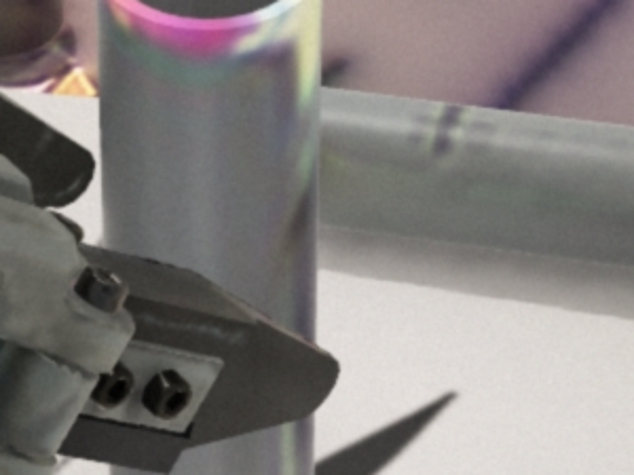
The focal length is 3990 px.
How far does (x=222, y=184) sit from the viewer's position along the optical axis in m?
0.468

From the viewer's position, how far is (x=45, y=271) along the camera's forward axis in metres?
0.398

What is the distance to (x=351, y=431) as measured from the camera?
0.574m

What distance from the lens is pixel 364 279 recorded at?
1.963ft

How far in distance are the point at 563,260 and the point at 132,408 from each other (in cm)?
17.7

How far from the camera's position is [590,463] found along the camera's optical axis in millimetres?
569

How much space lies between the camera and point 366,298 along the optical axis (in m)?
0.595

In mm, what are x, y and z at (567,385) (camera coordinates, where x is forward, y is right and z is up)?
(581, 36, -22)

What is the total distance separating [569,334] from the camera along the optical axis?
0.590 metres

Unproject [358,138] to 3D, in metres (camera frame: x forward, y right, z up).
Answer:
(0.594, 0.006, 0.015)

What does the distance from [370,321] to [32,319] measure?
7.64 inches

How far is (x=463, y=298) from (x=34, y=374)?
19.7 centimetres

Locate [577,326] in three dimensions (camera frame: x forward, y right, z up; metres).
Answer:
(0.591, 0.039, -0.013)

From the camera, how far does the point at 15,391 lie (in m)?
0.406

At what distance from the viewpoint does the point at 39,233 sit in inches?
15.55
